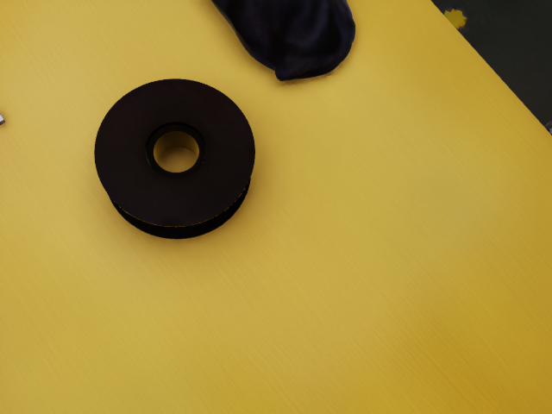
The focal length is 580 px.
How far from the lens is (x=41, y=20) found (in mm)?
821

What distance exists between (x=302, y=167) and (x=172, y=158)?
0.180m

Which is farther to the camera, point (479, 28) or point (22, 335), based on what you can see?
point (479, 28)

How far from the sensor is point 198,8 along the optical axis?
0.856 meters

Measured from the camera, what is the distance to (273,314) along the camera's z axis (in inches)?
29.26

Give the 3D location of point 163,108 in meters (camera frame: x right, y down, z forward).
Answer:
(-0.143, -0.125, 0.731)

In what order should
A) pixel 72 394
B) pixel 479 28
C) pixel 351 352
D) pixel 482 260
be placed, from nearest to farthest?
pixel 72 394
pixel 351 352
pixel 482 260
pixel 479 28

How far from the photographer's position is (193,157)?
2.592 feet

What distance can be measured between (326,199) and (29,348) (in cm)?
42.1

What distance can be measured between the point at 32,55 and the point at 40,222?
0.242m

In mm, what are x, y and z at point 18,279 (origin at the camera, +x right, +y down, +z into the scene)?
(-321, 90, 719)

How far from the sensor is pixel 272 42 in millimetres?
795

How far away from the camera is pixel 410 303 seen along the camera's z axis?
0.768 meters

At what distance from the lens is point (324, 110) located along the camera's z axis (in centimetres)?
83.3

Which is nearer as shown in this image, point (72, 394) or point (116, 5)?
point (72, 394)

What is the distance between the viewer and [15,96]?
0.785 metres

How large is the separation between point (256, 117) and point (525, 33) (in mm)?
1686
